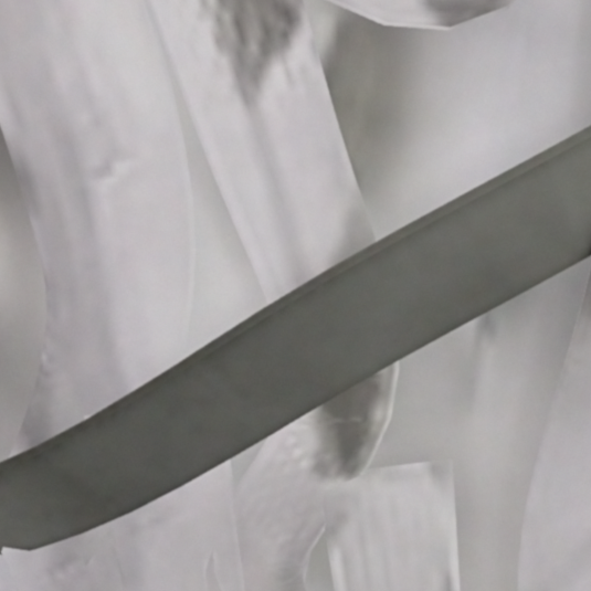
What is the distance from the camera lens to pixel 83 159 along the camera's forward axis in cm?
6.5

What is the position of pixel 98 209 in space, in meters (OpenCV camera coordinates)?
(-0.014, -0.006, 0.067)

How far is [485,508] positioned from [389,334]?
2.8 centimetres

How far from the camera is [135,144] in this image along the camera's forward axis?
65mm

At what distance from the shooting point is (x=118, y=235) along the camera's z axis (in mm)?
69

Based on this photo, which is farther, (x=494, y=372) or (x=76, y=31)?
(x=494, y=372)

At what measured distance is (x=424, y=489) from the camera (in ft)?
0.27

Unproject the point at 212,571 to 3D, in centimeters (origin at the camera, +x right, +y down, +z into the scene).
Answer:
(-0.8, 2.6, 8.5)

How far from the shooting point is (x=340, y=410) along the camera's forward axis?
0.08 m

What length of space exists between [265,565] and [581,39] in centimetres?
5.2

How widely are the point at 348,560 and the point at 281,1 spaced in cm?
5.0

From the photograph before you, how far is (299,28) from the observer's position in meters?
0.06

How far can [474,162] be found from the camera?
0.07m

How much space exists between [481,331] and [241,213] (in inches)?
1.01

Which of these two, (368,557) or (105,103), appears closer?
(105,103)

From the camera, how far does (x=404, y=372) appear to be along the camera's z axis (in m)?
0.08
